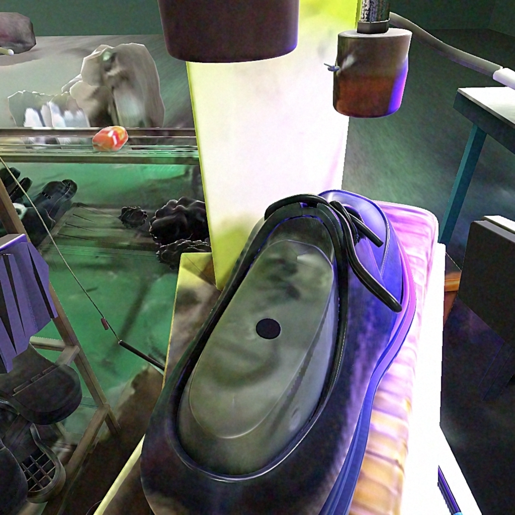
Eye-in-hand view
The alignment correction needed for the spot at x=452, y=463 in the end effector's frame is 193 millimetres right and 288 millimetres down.
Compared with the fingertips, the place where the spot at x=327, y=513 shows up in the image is lower.
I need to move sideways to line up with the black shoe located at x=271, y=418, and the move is 5 millimetres right.
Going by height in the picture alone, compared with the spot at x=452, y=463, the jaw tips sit higher.
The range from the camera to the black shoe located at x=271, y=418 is 117 millimetres.
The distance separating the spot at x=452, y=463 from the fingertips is 391 millimetres.
